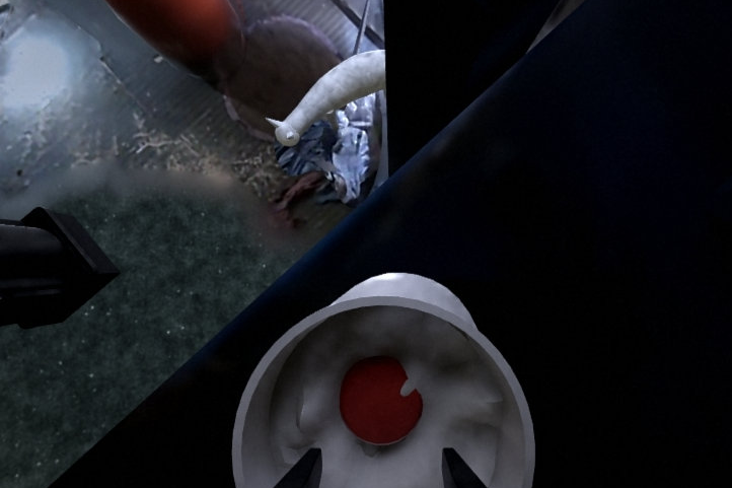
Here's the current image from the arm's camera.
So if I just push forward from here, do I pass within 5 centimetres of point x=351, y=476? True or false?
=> true
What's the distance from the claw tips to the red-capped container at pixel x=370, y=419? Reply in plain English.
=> Close to 2.3 centimetres.
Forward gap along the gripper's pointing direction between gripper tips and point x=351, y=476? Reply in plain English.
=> Approx. 1.5 centimetres.
